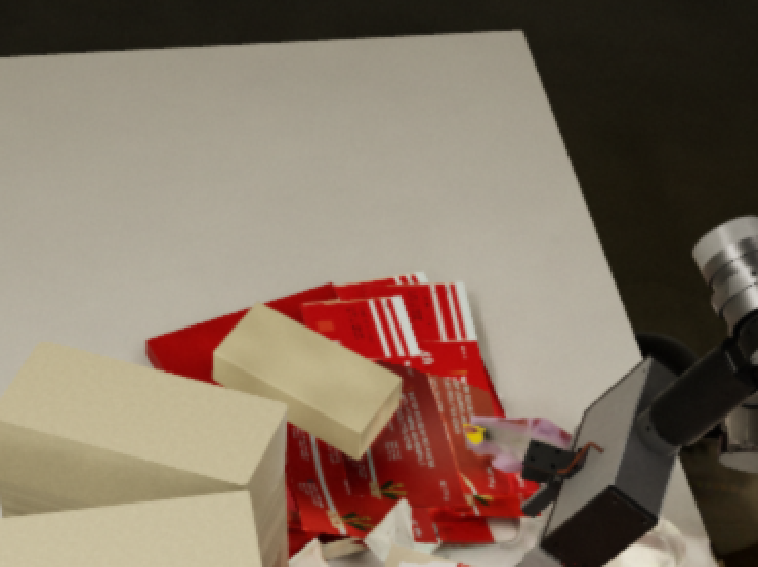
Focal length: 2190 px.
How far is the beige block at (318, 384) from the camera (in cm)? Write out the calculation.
Real size ≈ 17.3 cm
Edge pixels: (227, 334), (386, 422)
Apparent size = √((386 - 227)² + (422 - 334)²) = 182 px
Distance = focal length × real size / apparent size = 2190 × 17.3 / 182 = 208.2 cm
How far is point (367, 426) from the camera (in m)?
1.937
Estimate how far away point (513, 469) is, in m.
1.958
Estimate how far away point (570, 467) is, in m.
1.594
